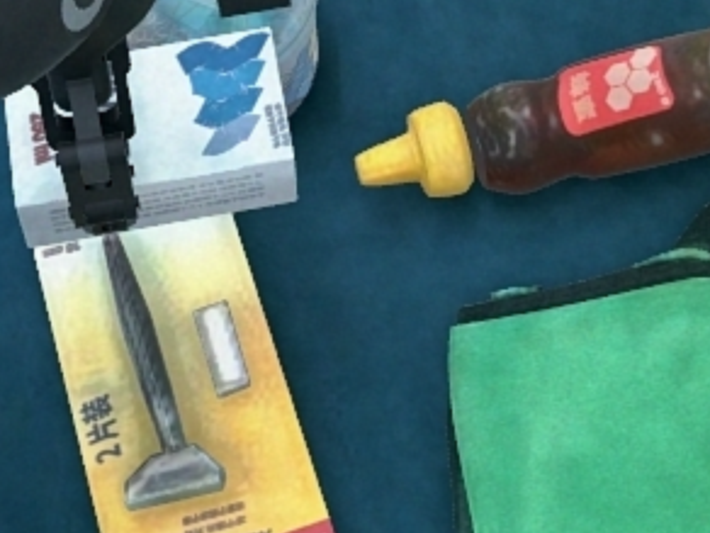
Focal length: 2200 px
Prompt: Measure how far point 195,47 and the brown sauce bottle at pixel 633,86 are from each other. I need it in centimetres. Format: JSON
Response: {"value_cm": 20}

Prompt: Measure how far point 604,478 and point 373,441 are from each other. I need it in centimetres. Format: JSON
Response: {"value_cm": 10}

Prompt: Measure how far point 314,193 and point 380,208 are from each other. I need it in centimetres. Format: JSON
Response: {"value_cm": 3}

Prompt: Measure how far point 468,127 and point 110,195 are from each other. I need it in centimetres. Format: JSON
Response: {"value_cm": 24}

Prompt: Tell me the distance from the viewpoint to the brown sauce bottle at pixel 633,86. I need it in centimetres. Format: JSON
Response: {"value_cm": 97}

Prompt: What's the camera's distance to point 468,127? I need it in centimetres. Format: JSON
Response: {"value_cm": 100}

